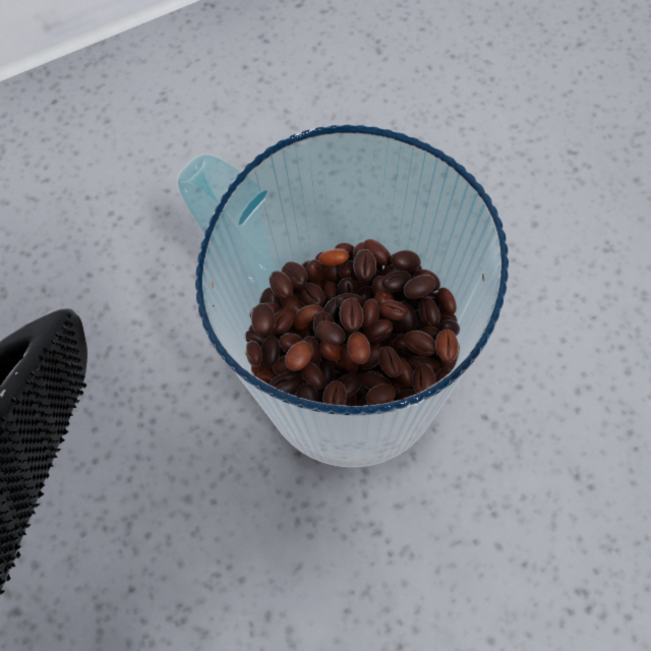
Input: Estimate the distance between the camera and the clear blue cup at (304,181). (Unit: cm) Just the number.
Output: 23.8
Input: Find the distance between the spot at pixel (117,248) and the camera. (Unit: cm) Just the number.
Output: 33.7
Input: What distance is the spot at pixel (146,200) from the camera at in cm? Just the number.
Output: 34.5
Input: Report the point-to-point distance between the spot at pixel (198,367) and the clear blue cup at (304,181). (Unit: cm) Just the number.
Output: 11.0
Input: Measure the straight-line distance from the spot at pixel (313,103) to the spot at pixel (146,200). (Unit: cm) Just the number.
Output: 8.9
Input: What's the spatial distance between the spot at pixel (511,323) and the spot at pixel (117,248) in cm? Just the number.
Output: 17.0
Input: Measure the straight-line distance from the spot at pixel (12,399) to the spot at pixel (417,593). (Unit: cm) Just the number.
Output: 21.6
